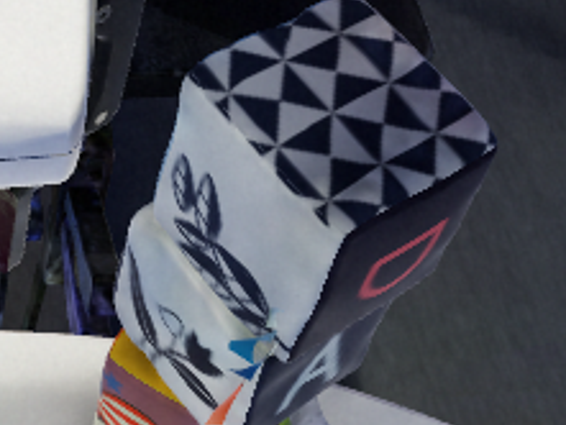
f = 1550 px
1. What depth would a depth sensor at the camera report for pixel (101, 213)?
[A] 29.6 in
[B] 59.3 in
[A]
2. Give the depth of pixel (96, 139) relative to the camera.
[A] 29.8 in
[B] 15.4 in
[A]
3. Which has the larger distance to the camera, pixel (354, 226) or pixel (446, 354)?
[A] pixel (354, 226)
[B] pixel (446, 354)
[B]
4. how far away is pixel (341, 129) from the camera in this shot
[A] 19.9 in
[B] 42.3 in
[A]
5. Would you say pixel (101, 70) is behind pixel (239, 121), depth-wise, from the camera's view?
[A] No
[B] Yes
[A]
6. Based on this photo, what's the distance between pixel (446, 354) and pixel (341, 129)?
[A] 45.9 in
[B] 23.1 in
[A]
